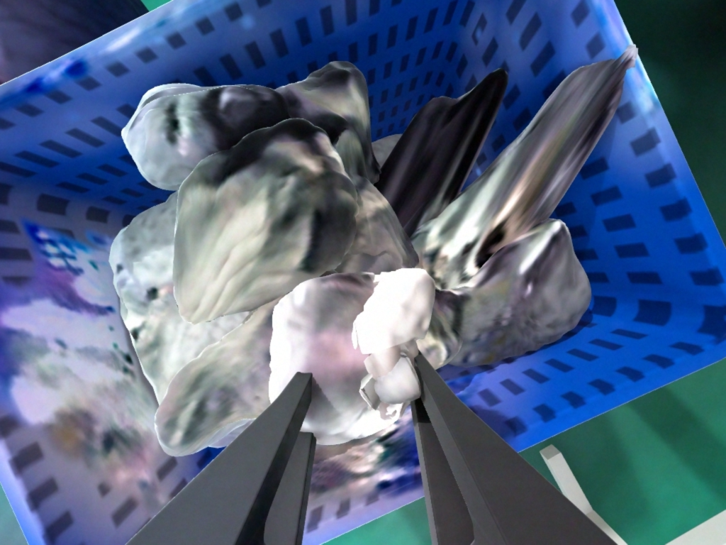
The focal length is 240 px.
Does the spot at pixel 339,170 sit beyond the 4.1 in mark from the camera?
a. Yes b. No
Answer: a. Yes
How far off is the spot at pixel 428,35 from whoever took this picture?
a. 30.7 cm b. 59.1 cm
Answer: a. 30.7 cm
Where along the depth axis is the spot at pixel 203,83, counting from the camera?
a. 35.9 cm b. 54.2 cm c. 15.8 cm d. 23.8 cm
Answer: d. 23.8 cm
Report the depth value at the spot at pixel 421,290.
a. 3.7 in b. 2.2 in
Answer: a. 3.7 in
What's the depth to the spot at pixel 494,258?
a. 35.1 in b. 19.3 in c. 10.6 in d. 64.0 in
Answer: c. 10.6 in
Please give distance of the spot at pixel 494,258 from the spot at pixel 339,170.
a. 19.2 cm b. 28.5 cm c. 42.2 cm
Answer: a. 19.2 cm
